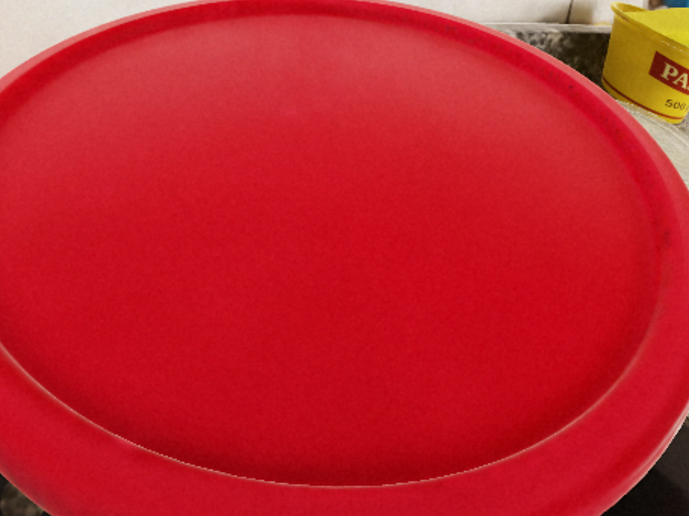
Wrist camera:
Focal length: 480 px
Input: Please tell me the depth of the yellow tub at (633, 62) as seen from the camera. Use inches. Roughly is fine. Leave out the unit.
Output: 15
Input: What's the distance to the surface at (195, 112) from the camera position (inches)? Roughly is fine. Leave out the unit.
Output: 2
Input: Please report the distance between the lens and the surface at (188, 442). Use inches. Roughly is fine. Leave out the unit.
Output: 1
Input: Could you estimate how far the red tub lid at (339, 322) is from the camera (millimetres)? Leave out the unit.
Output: 38
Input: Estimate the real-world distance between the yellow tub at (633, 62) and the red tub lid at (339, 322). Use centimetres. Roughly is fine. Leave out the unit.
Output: 47
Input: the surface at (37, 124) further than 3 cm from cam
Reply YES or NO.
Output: YES
